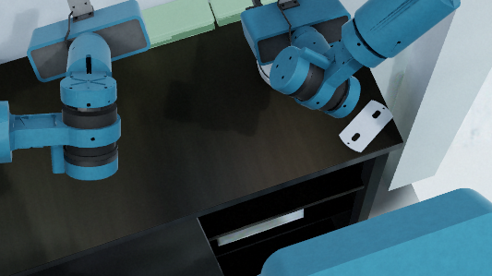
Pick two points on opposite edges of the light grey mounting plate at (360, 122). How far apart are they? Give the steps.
True size ~ 4.4 cm
Edges: (355, 116), (376, 135)
Size in the image = sqrt((376 - 355)**2 + (135 - 116)**2) = 28 px
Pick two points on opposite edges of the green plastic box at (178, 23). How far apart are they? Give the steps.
True size ~ 6.3 cm
Edges: (172, 1), (183, 38)
Size in the image = sqrt((183 - 172)**2 + (38 - 1)**2) = 39 px
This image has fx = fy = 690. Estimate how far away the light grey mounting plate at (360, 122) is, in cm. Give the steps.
Distance = focal length * true size / size in the image = 690 * 4.4 / 28 = 108.4 cm
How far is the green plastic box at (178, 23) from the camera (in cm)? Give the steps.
Distance = focal length * true size / size in the image = 690 * 6.3 / 39 = 111.5 cm
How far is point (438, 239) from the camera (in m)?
0.405
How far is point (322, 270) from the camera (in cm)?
39.5
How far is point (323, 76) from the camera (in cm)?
81.5
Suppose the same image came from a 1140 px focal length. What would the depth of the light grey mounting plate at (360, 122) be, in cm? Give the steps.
Distance = focal length * true size / size in the image = 1140 * 4.4 / 28 = 179.1 cm
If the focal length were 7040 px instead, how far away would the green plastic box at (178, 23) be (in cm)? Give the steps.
Distance = focal length * true size / size in the image = 7040 * 6.3 / 39 = 1137.2 cm
